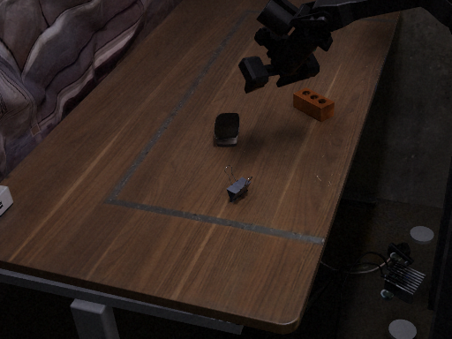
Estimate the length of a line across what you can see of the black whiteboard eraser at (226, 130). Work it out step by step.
True size ≈ 6.0 cm
Opposite edges: (213, 130), (239, 130)
Apparent size = 239 − 213 = 26 px
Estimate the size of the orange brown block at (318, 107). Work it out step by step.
True size ≈ 11.4 cm
Opposite edges: (293, 94), (333, 115)
Apparent size = √((333 − 293)² + (115 − 94)²) = 45 px
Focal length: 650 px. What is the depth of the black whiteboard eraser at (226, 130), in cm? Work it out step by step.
Distance = focal length × true size ÷ apparent size = 650 × 6.0 ÷ 26 = 150.0 cm
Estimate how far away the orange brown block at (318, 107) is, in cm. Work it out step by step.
Distance = focal length × true size ÷ apparent size = 650 × 11.4 ÷ 45 = 164.7 cm
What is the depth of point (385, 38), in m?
1.93
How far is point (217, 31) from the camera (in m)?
2.05
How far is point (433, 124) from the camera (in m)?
2.43
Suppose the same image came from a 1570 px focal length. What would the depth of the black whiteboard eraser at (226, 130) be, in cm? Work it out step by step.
Distance = focal length × true size ÷ apparent size = 1570 × 6.0 ÷ 26 = 362.3 cm
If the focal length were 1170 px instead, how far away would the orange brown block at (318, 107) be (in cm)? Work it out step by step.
Distance = focal length × true size ÷ apparent size = 1170 × 11.4 ÷ 45 = 296.4 cm
